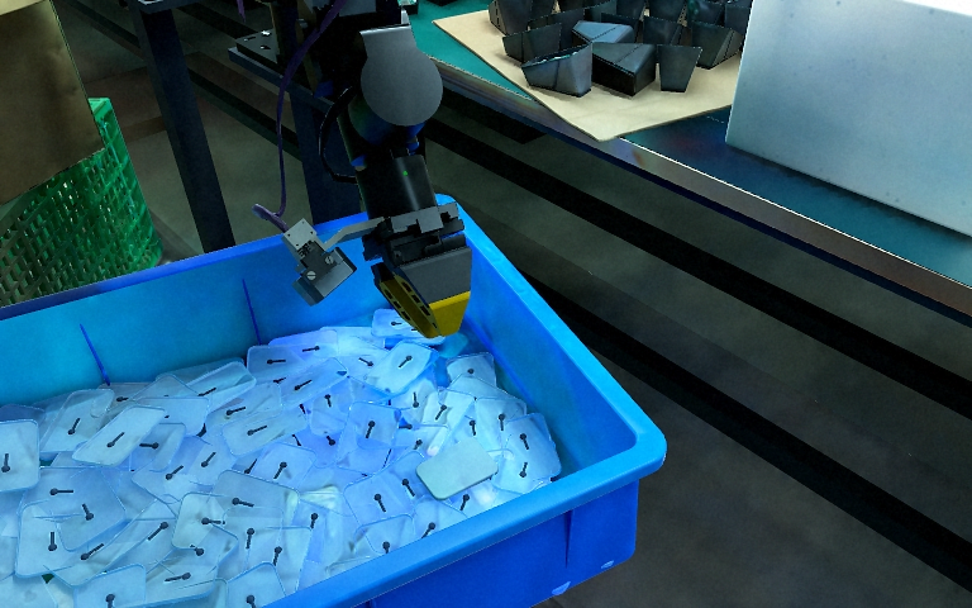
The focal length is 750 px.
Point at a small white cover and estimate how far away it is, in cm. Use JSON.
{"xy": [449, 475], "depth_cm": 66.3}
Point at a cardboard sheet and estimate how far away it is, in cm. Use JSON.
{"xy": [611, 122], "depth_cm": 68.8}
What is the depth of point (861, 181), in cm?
58.1
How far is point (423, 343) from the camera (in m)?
0.81
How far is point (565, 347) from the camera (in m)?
0.62
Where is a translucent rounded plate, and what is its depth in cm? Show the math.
Location: (109, 437)
Edges: (89, 464), (157, 406)
Size in the image = √((157 - 89)² + (464 - 406)²) = 89 px
Physical size ≈ 7.8 cm
Depth = focal length × physical size / size in the image = 750 × 7.8 / 89 = 65.7 cm
